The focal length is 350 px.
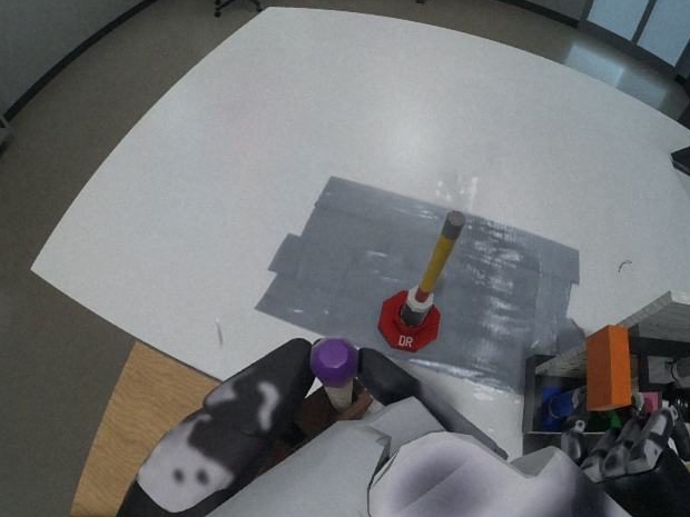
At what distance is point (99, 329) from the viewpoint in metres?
1.080

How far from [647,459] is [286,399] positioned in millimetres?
176

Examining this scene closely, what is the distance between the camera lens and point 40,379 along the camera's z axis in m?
0.967

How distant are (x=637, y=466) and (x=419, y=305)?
0.194m

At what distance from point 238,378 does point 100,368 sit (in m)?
1.306

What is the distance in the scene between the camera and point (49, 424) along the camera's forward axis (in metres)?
0.887

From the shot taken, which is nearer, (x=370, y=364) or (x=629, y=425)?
(x=370, y=364)

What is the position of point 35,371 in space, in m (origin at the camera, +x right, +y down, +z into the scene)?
(-1.251, 0.454, 0.979)

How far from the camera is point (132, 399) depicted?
29.1cm

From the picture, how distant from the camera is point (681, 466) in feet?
0.324

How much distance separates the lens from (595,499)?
0.051 ft

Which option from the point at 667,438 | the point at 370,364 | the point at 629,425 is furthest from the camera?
the point at 629,425

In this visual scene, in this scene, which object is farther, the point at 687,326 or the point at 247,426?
the point at 687,326

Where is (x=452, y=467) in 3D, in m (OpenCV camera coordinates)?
(0.007, 0.013, 0.019)

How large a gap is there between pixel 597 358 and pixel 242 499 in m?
0.189

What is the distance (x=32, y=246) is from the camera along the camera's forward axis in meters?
1.270

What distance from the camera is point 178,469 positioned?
6.3 cm
